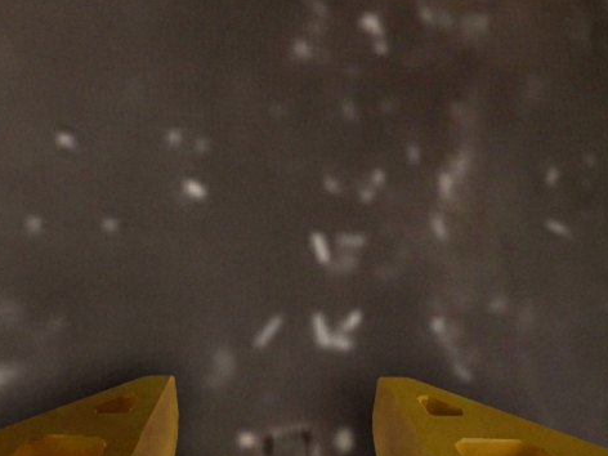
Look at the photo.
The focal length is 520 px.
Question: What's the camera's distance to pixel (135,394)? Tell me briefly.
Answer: Maybe 3.2 inches.

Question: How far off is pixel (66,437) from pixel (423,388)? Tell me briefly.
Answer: They're about 2.1 inches apart.

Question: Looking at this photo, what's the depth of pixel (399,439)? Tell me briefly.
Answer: Approximately 3.2 inches.

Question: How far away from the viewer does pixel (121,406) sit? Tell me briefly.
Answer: Looks like 3.1 inches.

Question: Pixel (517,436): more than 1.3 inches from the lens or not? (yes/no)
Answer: Yes

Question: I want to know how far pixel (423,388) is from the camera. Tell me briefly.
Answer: That's 3.4 inches.

